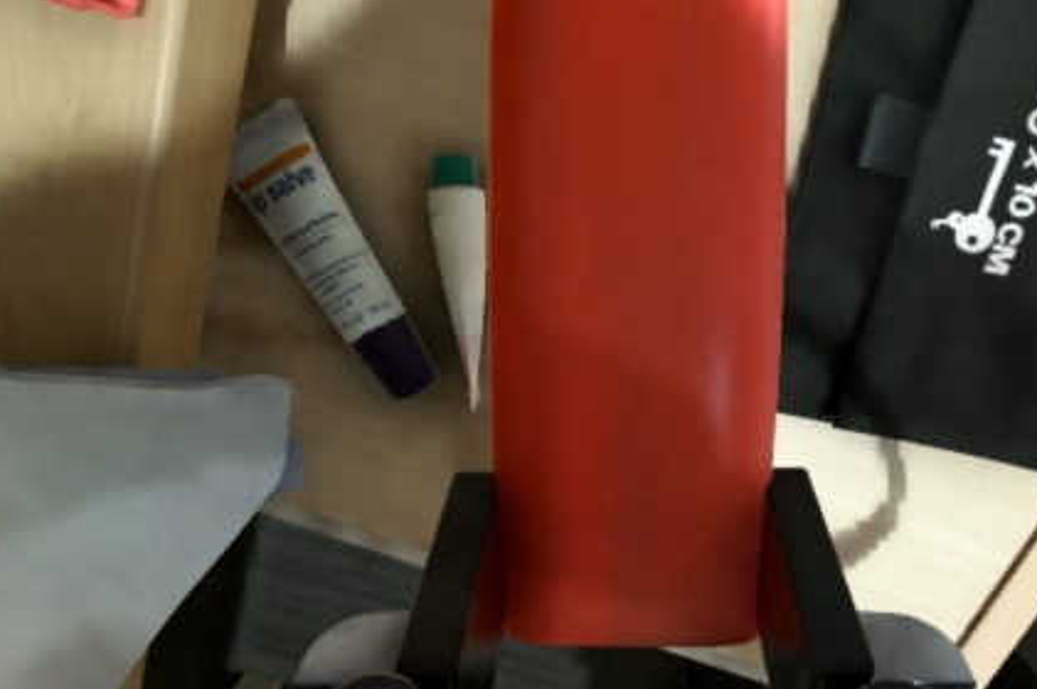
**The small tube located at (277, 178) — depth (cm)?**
Around 17.4 cm.

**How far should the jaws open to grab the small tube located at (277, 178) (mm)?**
Around 21 mm.

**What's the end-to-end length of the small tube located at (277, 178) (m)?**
Around 0.063 m.

